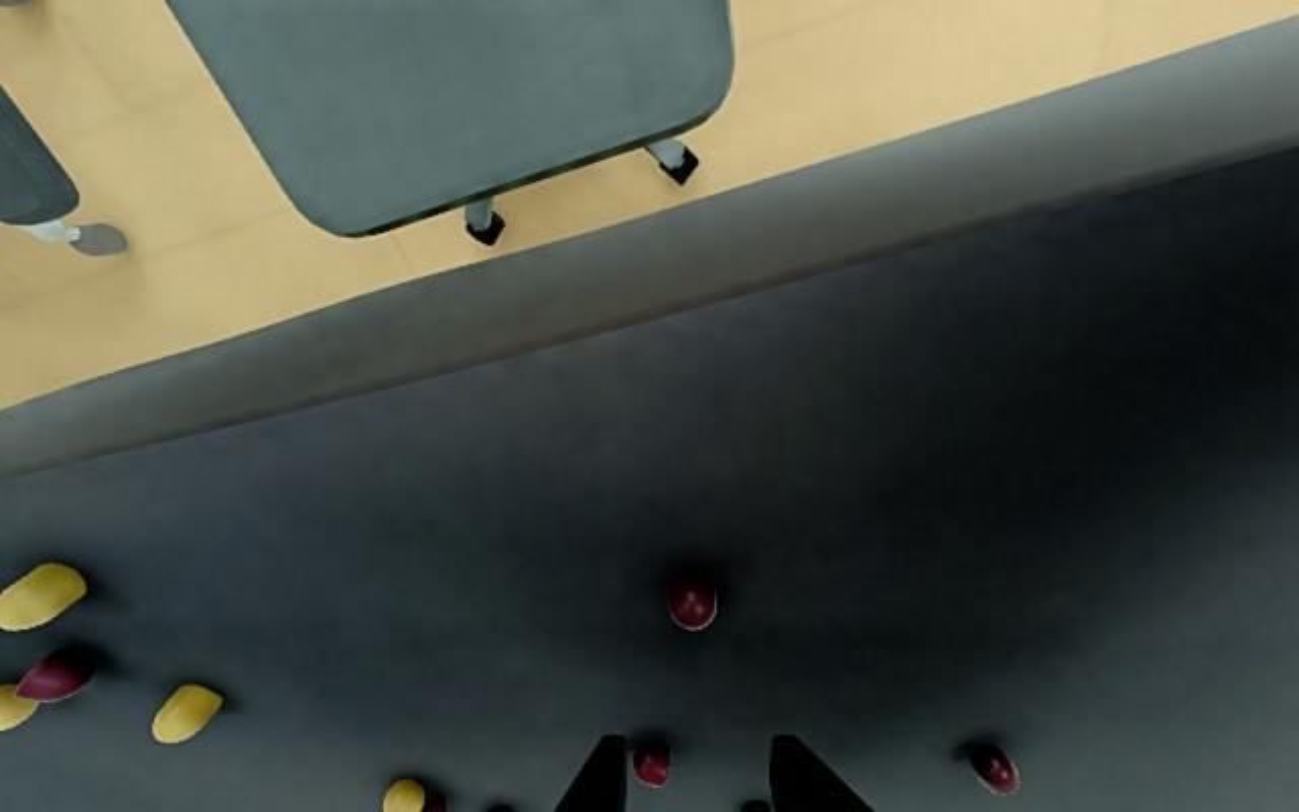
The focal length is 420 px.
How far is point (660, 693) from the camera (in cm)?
14.1
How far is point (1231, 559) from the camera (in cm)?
11.0
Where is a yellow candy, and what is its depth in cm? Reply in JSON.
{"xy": [27, 607], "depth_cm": 10.4}
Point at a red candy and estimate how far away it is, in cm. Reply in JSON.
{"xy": [687, 601], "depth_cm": 10.4}
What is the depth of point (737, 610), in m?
0.120
